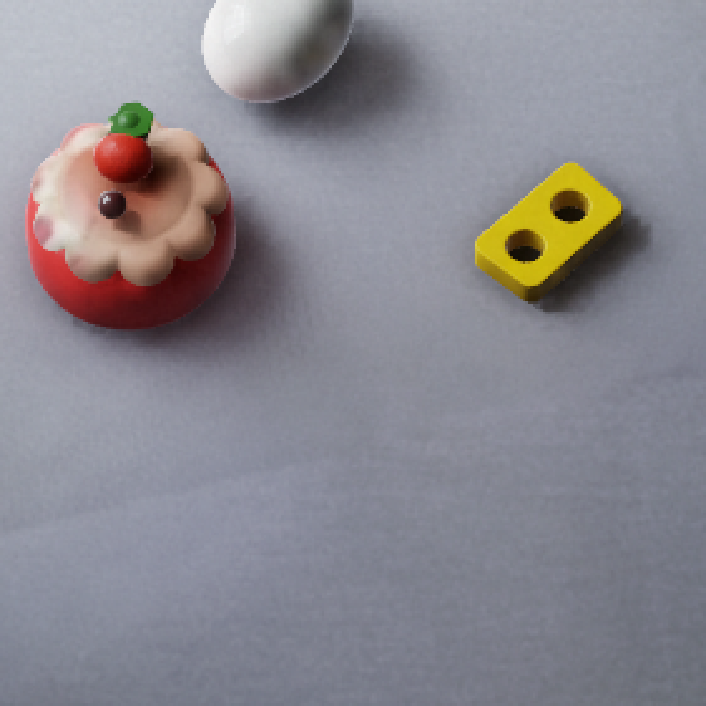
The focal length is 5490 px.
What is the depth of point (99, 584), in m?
1.643
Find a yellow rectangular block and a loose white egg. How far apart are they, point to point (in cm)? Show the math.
Yellow rectangular block: pixel (543, 227), depth ≈ 169.3 cm
Loose white egg: pixel (257, 38), depth ≈ 170.3 cm
Offset in the image plane ≈ 10.6 cm
Depth offset = 170.3 - 169.3 = 1.0 cm
Straight-line distance = √(offset in the image plane² + depth offset²) = √(10.6² + 1.0²) = 10.6 cm
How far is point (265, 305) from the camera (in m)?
1.694
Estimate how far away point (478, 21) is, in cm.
174.8
